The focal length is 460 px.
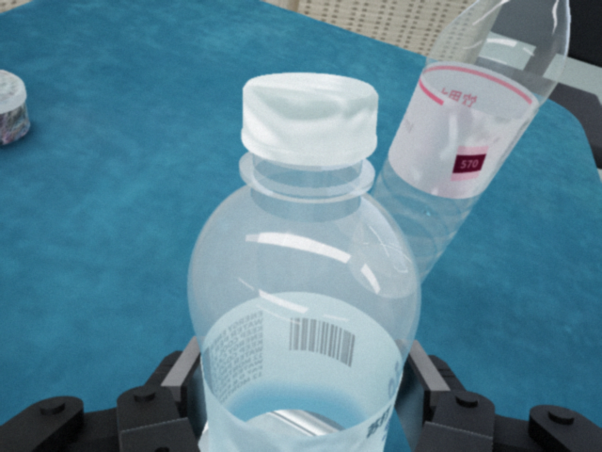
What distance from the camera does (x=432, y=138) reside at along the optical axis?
0.798 feet

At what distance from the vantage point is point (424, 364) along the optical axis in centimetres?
12.7

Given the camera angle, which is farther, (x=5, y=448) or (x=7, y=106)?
(x=7, y=106)

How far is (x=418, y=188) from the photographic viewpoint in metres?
0.26

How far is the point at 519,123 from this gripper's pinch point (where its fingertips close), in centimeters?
17.1

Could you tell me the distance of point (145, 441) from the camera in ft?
0.26

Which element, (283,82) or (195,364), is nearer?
(283,82)

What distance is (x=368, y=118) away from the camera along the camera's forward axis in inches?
3.60

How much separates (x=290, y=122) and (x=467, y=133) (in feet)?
0.57

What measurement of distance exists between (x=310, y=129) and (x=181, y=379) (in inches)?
2.82

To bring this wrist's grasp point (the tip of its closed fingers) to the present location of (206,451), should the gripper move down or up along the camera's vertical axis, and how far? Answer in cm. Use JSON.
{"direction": "down", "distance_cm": 6.4}

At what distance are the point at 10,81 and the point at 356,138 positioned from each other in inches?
14.73

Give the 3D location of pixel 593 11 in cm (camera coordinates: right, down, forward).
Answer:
(90.4, -66.2, 141.2)

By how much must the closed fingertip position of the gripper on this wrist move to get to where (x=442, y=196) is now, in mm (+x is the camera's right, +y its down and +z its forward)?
(79, -63, 112)

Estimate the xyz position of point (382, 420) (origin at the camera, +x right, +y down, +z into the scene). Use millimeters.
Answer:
(21, 49, 116)

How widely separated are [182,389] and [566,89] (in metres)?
1.73

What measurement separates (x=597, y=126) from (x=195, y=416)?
5.093 ft

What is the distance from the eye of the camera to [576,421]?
9.7 centimetres

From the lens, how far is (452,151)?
0.24 meters

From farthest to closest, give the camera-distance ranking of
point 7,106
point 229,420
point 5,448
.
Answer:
point 7,106 → point 229,420 → point 5,448

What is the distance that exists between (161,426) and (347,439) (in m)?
0.05

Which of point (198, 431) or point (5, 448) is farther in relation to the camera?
point (198, 431)

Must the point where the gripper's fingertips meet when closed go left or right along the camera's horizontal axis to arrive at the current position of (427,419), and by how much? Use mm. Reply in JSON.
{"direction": "right", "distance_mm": 30}

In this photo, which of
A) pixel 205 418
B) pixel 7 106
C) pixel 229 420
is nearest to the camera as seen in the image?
pixel 229 420

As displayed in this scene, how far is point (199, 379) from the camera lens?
12.6cm

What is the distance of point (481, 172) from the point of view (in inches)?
9.89

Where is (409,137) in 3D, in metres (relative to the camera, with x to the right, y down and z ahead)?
(0.061, -0.049, 0.255)
